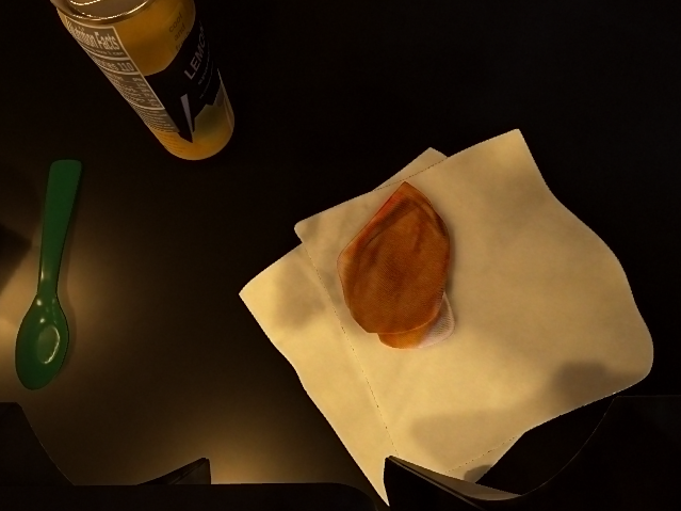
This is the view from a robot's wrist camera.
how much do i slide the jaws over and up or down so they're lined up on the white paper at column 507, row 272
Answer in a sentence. Aiming the tool tip at the white paper at column 507, row 272 without moving forward requires 0.139 m to the right and 0.013 m up.
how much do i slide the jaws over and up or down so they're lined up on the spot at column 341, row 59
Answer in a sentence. Aiming the tool tip at the spot at column 341, row 59 without moving forward requires 0.039 m to the right and 0.144 m up.
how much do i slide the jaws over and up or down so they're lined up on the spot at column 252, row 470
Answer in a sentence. Aiming the tool tip at the spot at column 252, row 470 without moving forward requires 0.024 m to the left and 0.093 m down.
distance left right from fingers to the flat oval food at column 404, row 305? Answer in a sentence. The left/right gap between the gripper fingers and the flat oval food at column 404, row 305 measures 0.070 m to the right.
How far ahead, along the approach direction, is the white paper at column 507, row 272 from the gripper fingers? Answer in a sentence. The fingertips would come level with the white paper at column 507, row 272 after a forward move of 0.127 m.
